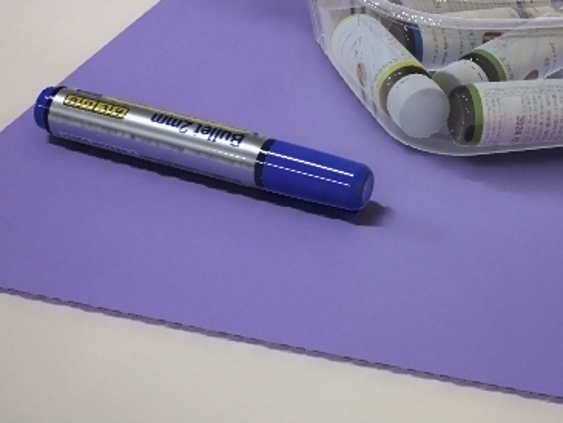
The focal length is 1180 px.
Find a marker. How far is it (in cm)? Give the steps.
Pixel: (141, 122)
Opposite edges: (146, 160), (159, 109)
Size in the image = sqrt((159 - 146)^2 + (160 - 109)^2) = 53 px
True size ≈ 1.8 cm
Distance = focal length * true size / size in the image = 1180 * 1.8 / 53 = 40.1 cm
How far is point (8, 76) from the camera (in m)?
0.487
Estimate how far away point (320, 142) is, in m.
0.450
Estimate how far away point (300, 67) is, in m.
0.513
